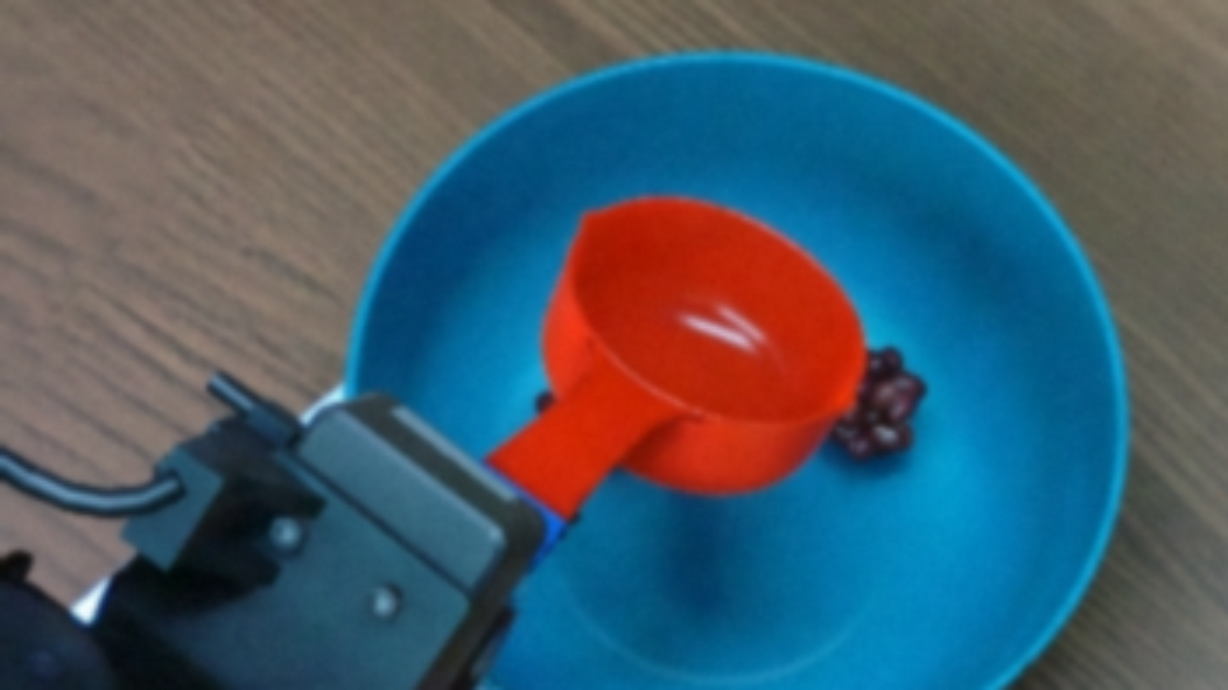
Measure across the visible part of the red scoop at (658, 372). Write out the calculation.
True size: about 6.4 cm
Edge pixels: (595, 210), (705, 493)
Size in pixels = sqrt((705 - 595)^2 + (493 - 210)^2) = 304 px
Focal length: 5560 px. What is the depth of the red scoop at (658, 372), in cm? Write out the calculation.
Depth = focal length * true size / size in pixels = 5560 * 6.4 / 304 = 117.1 cm
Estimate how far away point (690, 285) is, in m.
1.158
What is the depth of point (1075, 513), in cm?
120.7
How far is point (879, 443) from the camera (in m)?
1.234
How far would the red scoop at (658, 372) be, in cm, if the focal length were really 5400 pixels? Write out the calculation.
Depth = focal length * true size / size in pixels = 5400 * 6.4 / 304 = 113.7 cm
